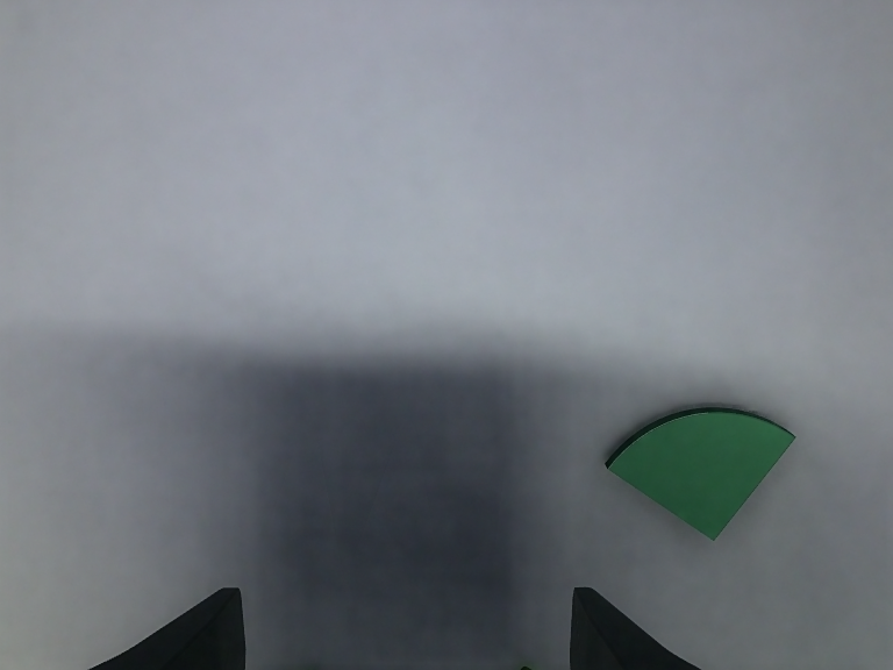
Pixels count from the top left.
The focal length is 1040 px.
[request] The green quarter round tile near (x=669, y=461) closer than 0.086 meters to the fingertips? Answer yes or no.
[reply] Yes
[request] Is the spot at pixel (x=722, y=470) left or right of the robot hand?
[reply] right
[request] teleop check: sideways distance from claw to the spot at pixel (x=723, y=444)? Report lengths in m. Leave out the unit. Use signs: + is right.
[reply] +0.058
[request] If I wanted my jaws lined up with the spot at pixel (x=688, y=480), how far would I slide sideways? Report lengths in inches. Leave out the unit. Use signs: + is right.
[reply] +2.0
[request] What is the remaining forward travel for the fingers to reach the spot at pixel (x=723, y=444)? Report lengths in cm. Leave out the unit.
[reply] 3.8
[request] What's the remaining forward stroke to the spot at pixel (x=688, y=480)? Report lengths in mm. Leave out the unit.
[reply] 37
